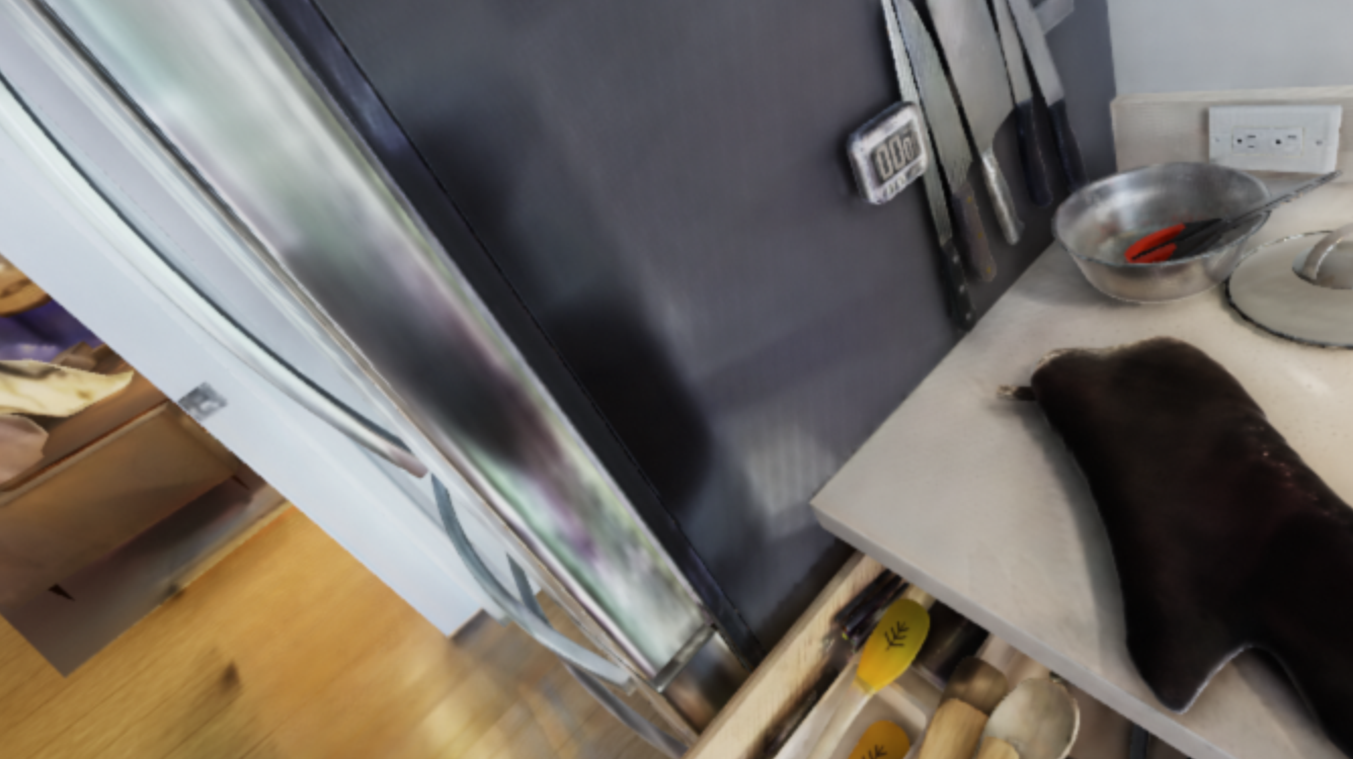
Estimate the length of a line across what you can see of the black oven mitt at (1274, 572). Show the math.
Actual span ≈ 17.9 cm
Opposite edges: (1152, 695), (1345, 502)
Span in the image = sqrt((1345 - 1152)^2 + (695 - 502)^2) = 273 px
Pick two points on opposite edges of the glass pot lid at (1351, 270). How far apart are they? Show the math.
Actual span ≈ 11.5 cm
Opposite edges: (1351, 222), (1351, 350)
Span in the image = 350 - 222 = 128 px
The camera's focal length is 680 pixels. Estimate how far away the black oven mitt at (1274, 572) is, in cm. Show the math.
Distance = focal length * actual span / span in the image = 680 * 17.9 / 273 = 44.6 cm
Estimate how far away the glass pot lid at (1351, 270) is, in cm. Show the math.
Distance = focal length * actual span / span in the image = 680 * 11.5 / 128 = 61.1 cm
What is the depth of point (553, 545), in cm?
51.4
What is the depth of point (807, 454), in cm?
65.6
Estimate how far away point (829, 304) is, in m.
0.630
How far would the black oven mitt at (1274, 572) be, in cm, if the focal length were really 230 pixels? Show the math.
Distance = focal length * actual span / span in the image = 230 * 17.9 / 273 = 15.1 cm
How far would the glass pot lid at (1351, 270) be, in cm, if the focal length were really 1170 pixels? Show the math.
Distance = focal length * actual span / span in the image = 1170 * 11.5 / 128 = 105.1 cm
